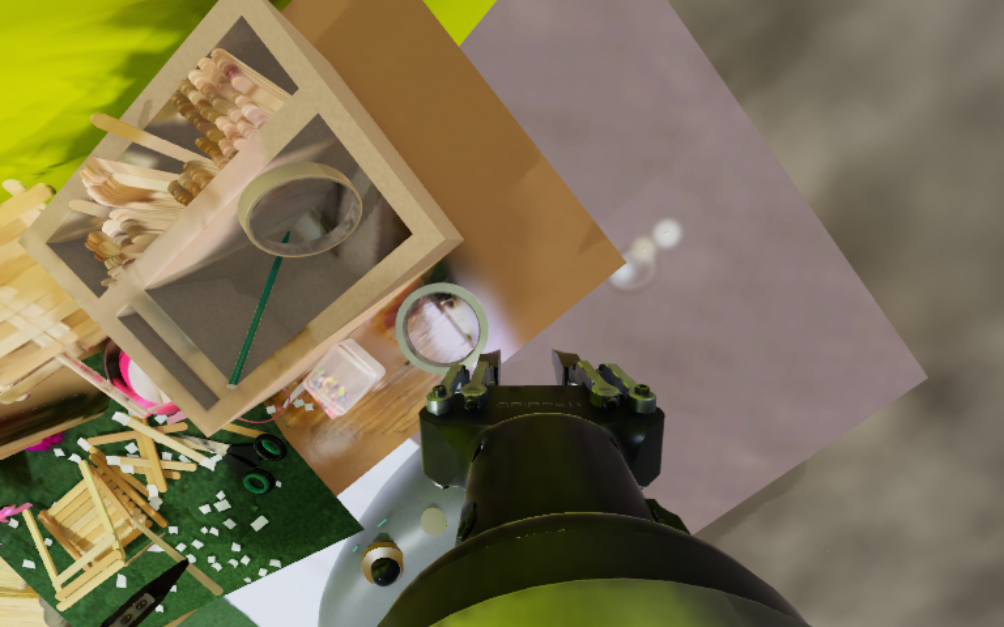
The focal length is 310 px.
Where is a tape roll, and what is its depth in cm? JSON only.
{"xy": [310, 248], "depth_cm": 29.1}
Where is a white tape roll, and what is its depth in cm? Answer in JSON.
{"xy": [412, 353], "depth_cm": 32.9}
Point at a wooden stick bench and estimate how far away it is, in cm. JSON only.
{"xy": [120, 507], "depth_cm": 36.2}
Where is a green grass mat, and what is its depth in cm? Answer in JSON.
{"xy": [324, 521], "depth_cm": 37.4}
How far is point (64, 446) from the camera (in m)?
0.36
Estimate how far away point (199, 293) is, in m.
0.27
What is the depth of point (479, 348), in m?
0.33
